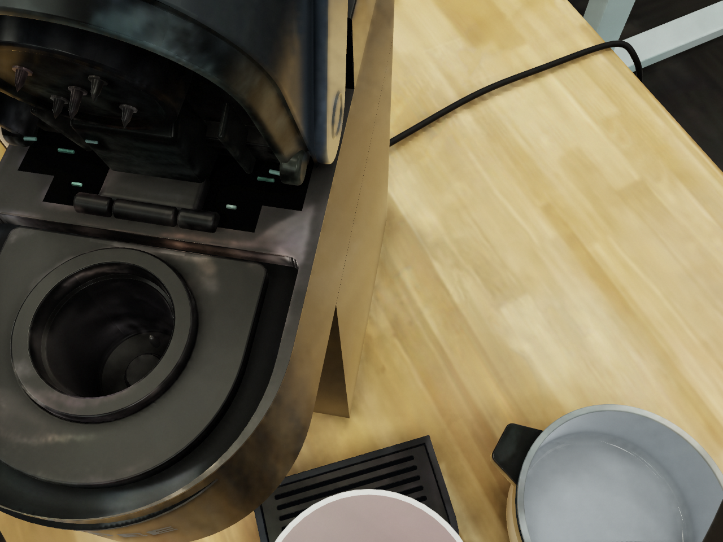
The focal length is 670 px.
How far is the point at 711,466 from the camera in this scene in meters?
0.39

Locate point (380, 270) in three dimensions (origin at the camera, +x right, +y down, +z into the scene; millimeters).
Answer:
(15, 0, 525)

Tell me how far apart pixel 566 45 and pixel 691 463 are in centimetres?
39.9

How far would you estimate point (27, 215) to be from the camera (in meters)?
0.23

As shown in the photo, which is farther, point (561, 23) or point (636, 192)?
point (561, 23)

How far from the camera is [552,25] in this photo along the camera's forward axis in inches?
25.37

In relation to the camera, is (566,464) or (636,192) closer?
(566,464)

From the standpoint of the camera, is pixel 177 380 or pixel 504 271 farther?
pixel 504 271

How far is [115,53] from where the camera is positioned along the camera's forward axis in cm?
15.4

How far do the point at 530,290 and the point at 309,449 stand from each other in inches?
8.09

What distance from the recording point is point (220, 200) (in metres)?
0.23

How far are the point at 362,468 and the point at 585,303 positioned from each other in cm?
21.5

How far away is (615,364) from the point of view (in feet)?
1.60

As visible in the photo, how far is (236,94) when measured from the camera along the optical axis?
0.16m

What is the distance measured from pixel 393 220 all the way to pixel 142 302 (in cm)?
32.9

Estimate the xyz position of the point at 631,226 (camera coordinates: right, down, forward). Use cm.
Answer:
(21.8, -3.6, 54.0)

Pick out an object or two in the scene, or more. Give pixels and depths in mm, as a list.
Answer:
- black cable (562, 59): 613 mm

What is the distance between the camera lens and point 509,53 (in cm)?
62.8
